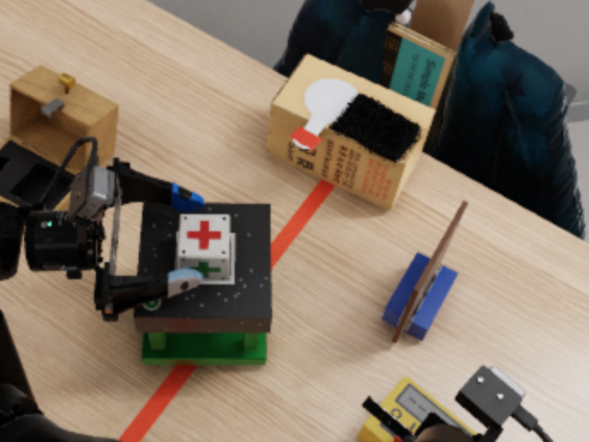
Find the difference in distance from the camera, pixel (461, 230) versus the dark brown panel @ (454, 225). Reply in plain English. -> Relative to the dark brown panel @ (454, 225), pixel (461, 230) is further back by 15.4 centimeters.
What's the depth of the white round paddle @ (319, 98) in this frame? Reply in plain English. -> From the lens, the white round paddle @ (319, 98) is about 96.8 centimeters away.
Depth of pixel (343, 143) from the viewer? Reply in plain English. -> Looking through the camera, pixel (343, 143) is about 95.6 centimeters away.
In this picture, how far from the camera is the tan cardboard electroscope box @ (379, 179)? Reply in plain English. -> The distance from the camera to the tan cardboard electroscope box @ (379, 179) is 97.5 centimeters.
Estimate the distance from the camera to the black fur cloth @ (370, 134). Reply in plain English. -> The z-distance from the camera to the black fur cloth @ (370, 134) is 93.6 centimeters.
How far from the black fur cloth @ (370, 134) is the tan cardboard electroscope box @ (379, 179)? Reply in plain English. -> The segment joining the tan cardboard electroscope box @ (379, 179) and the black fur cloth @ (370, 134) has a length of 6.4 centimeters.
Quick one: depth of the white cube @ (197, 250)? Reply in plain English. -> In this image, the depth of the white cube @ (197, 250) is roughly 78.0 centimeters.
